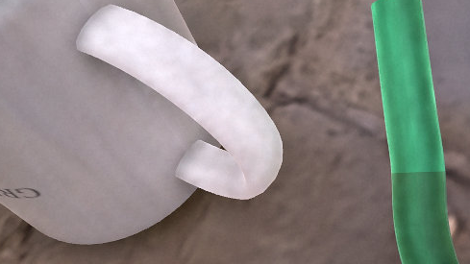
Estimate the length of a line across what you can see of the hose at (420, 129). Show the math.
True size: about 1.3 cm
Endpoints: (386, 134), (439, 127)
Size in the image = sqrt((439 - 386)^2 + (134 - 127)^2) = 53 px
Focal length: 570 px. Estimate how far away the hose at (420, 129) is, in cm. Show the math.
Depth = focal length * true size / size in the image = 570 * 1.3 / 53 = 14.0 cm
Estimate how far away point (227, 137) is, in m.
0.129
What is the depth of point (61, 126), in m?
0.141
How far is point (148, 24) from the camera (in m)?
0.129
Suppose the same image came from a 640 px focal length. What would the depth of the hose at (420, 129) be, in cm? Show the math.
Depth = focal length * true size / size in the image = 640 * 1.3 / 53 = 15.7 cm
